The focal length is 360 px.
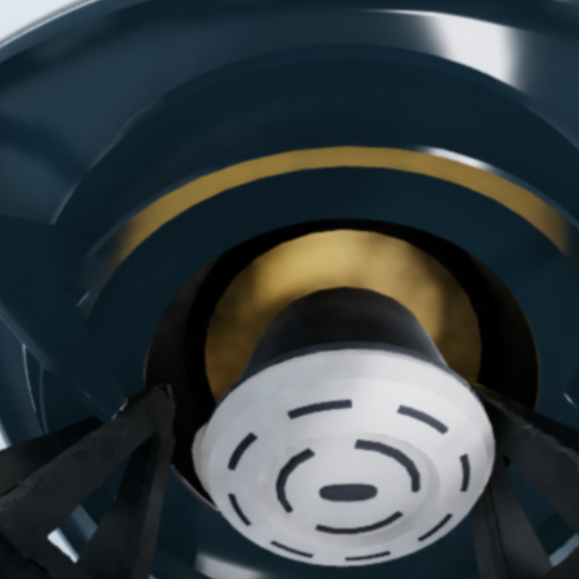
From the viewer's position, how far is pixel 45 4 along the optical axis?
5.1cm

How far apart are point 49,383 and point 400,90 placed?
90mm

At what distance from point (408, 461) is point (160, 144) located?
3.12 inches

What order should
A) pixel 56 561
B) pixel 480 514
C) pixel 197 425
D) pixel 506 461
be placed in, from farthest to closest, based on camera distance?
1. pixel 197 425
2. pixel 506 461
3. pixel 480 514
4. pixel 56 561

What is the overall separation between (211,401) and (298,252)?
6.7 cm

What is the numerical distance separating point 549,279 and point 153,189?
9.1 centimetres

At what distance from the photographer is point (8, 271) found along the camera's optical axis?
0.047 meters

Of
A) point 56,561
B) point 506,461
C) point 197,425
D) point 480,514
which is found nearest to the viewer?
point 56,561

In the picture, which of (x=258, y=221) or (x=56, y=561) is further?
(x=258, y=221)

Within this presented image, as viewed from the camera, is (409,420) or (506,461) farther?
(506,461)

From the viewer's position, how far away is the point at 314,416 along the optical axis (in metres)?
0.063

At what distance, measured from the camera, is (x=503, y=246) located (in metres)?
0.070

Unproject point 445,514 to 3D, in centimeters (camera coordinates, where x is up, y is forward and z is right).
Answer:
(-5.3, 6.7, 3.6)

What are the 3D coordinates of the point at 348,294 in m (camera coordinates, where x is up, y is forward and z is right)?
(-0.001, 0.105, 0.017)

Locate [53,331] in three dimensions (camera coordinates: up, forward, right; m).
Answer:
(-0.007, 0.048, -0.037)

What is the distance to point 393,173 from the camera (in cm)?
6.8

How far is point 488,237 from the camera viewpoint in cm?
7.0

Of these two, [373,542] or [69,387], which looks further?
[373,542]

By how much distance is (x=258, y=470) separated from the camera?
0.068 m

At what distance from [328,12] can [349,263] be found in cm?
10.0

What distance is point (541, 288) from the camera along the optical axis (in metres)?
0.071

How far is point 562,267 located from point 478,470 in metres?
0.050

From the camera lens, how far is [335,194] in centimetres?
7.2
